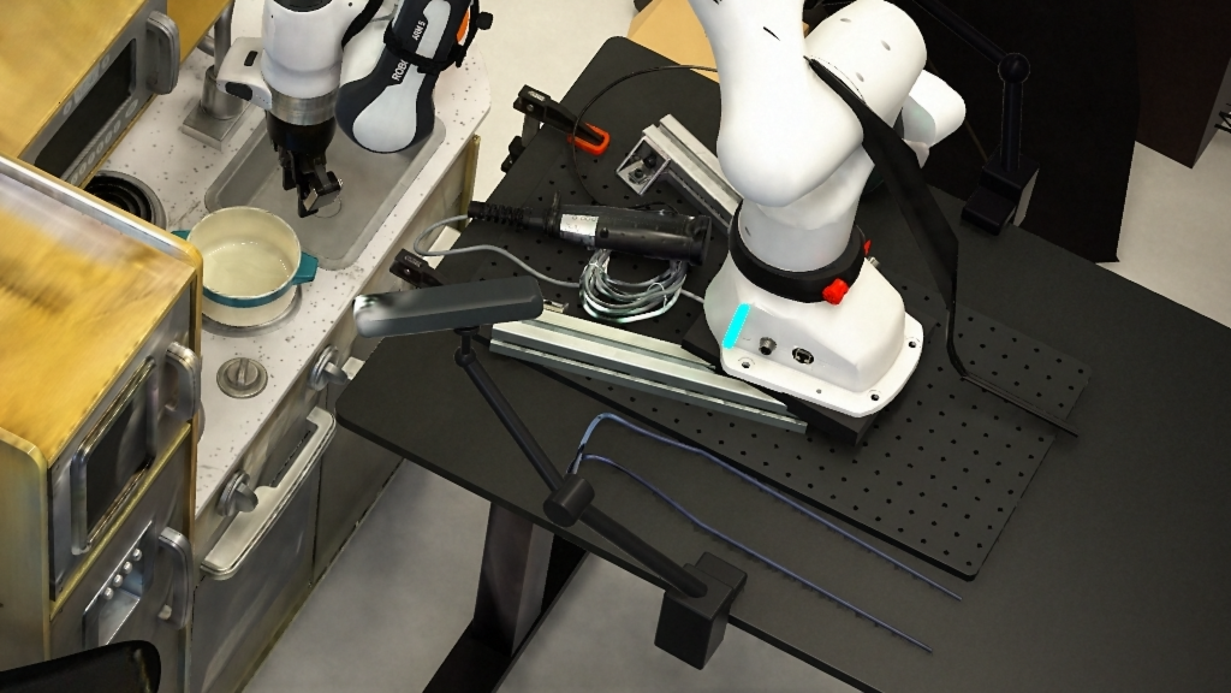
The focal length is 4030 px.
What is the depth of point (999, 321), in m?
4.199
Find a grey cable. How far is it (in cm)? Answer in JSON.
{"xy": [604, 308], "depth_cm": 410.5}
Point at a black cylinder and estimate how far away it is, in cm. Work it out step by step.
Pixel: (631, 231)
Edge pixels: (471, 200), (709, 242)
Apparent span = sqrt((709 - 471)^2 + (242 - 200)^2) = 242 px
True span ≈ 25.6 cm
Distance from the camera = focal length * true span / apparent span = 4030 * 25.6 / 242 = 426.3 cm
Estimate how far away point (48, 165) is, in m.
4.033
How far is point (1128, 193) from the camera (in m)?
5.311
